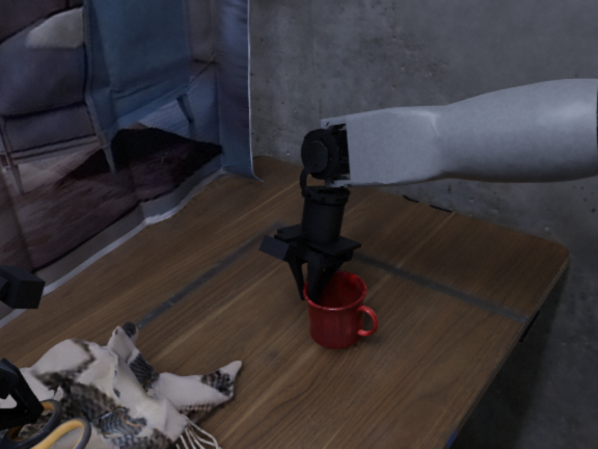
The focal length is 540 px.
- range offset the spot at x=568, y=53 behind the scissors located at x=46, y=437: 35.4 centimeters
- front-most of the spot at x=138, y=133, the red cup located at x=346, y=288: The red cup located at x=346, y=288
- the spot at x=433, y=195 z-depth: 108.3 centimeters
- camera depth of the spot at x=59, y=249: 91.9 centimeters
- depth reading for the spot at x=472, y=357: 74.7 centimeters
